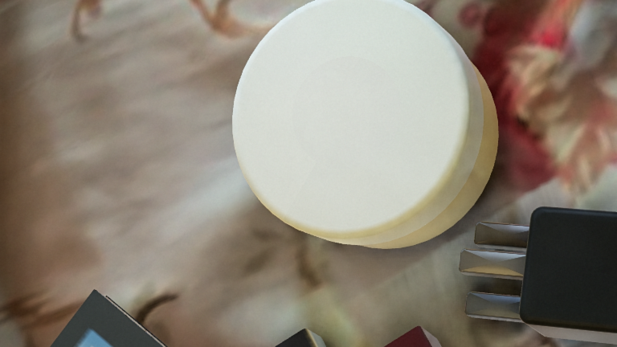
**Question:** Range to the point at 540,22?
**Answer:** Around 0.425 meters.

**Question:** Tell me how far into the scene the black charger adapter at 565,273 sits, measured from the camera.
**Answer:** Around 0.383 meters.

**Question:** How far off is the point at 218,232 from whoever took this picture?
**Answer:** Around 0.439 meters.

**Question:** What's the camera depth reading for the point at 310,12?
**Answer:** Around 0.403 meters.

